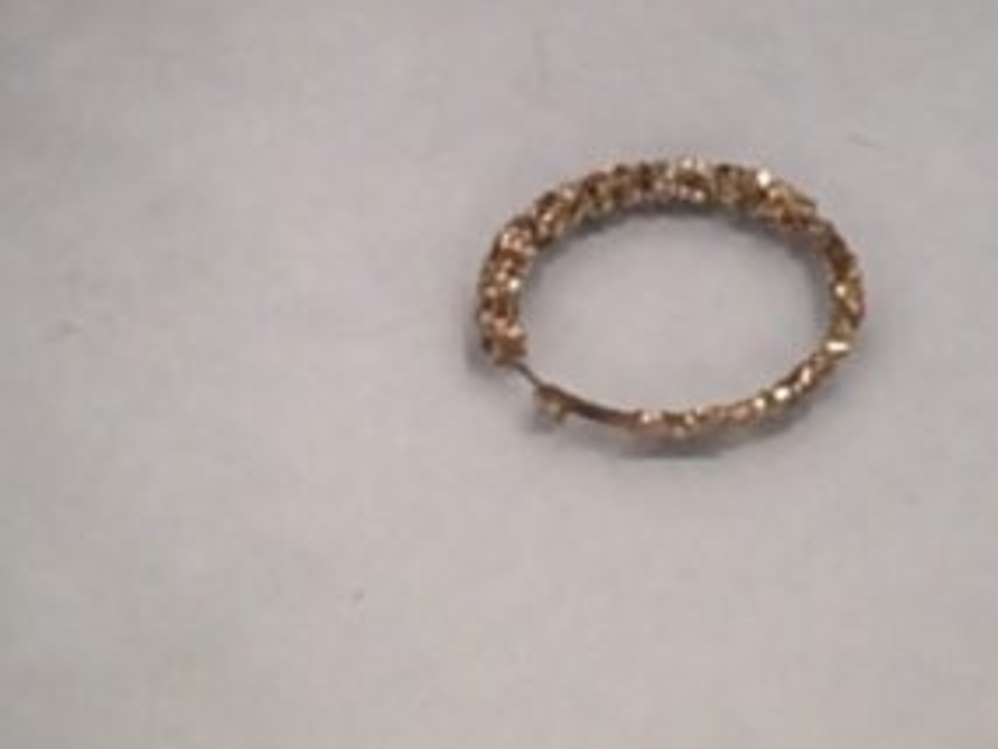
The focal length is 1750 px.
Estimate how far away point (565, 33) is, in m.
0.254
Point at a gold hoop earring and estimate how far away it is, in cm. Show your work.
Location: (639, 176)
Endpoints: (476, 297), (864, 297)
Span in the image = 864 - 476 = 388 px
Actual span ~ 4.5 cm
Distance from the camera = focal length * actual span / span in the image = 1750 * 4.5 / 388 = 20.3 cm
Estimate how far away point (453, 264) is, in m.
0.221
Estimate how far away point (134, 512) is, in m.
0.197
